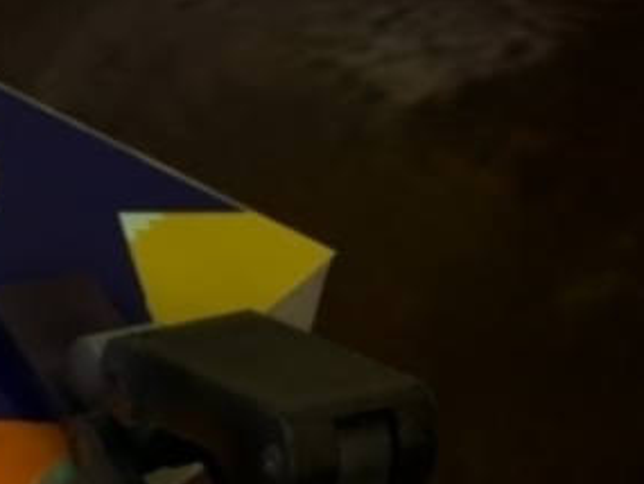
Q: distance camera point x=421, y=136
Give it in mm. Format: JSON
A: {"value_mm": 1161}
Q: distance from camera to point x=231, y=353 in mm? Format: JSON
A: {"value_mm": 646}
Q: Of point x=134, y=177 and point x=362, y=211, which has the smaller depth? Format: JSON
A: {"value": "point x=134, y=177"}
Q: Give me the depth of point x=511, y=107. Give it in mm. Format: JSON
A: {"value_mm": 1181}
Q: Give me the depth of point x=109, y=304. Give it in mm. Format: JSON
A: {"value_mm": 706}
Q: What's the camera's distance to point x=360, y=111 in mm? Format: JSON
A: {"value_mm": 1166}
